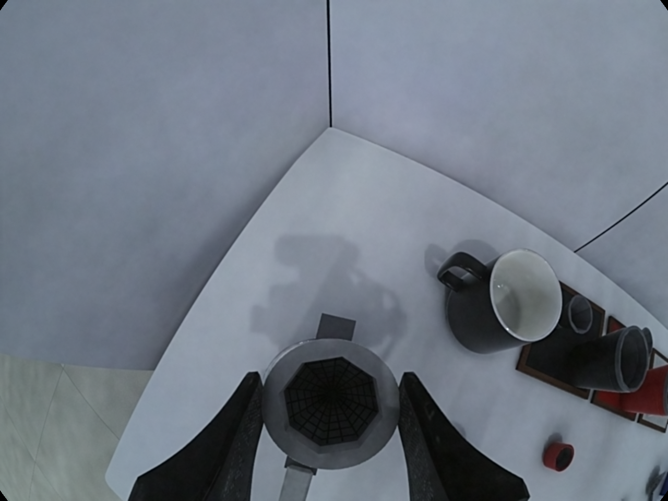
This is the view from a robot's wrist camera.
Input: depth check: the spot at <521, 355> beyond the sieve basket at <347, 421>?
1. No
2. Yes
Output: 2. Yes
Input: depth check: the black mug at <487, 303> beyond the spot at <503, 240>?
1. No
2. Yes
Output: 1. No
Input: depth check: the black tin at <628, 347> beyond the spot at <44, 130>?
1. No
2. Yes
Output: 2. Yes
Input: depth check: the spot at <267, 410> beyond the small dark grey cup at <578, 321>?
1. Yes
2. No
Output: 2. No
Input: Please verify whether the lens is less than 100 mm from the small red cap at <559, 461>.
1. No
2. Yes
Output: 1. No
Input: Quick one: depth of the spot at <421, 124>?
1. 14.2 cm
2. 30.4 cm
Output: 2. 30.4 cm
